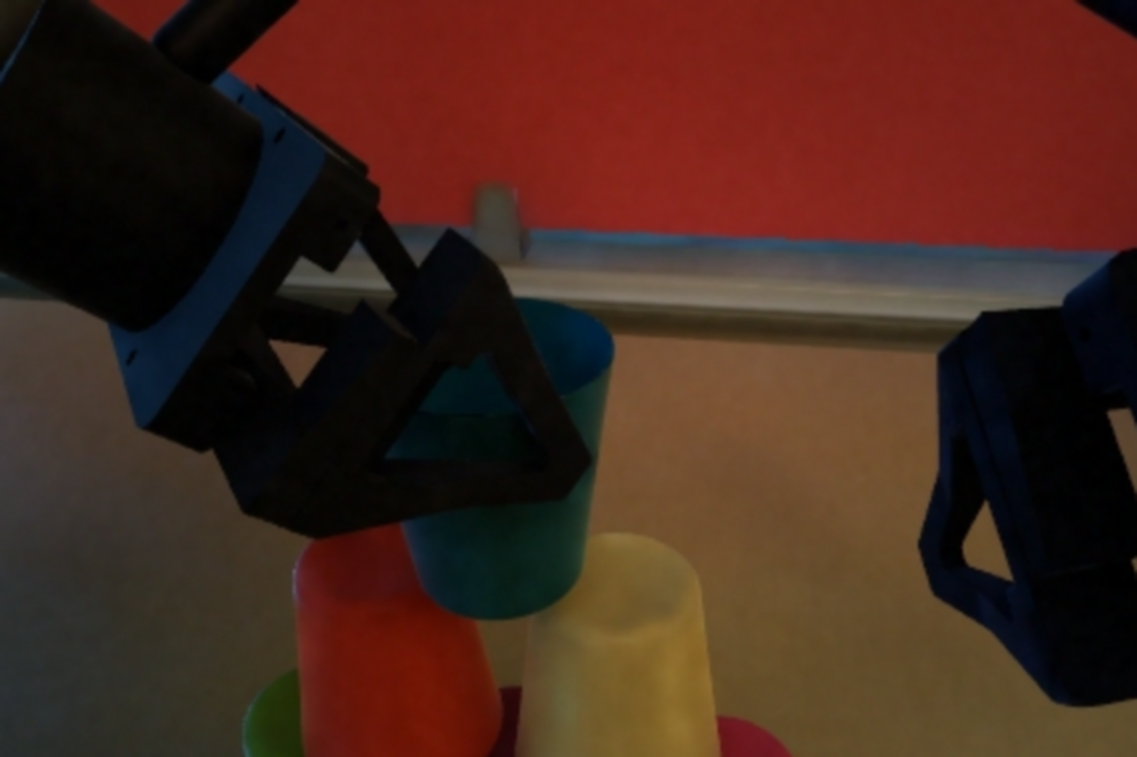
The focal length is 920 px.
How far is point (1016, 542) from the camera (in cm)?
15.6
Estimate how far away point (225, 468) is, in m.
0.18
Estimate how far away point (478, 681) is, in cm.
33.1
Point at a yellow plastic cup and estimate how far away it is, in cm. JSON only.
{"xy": [658, 753], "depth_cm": 29.7}
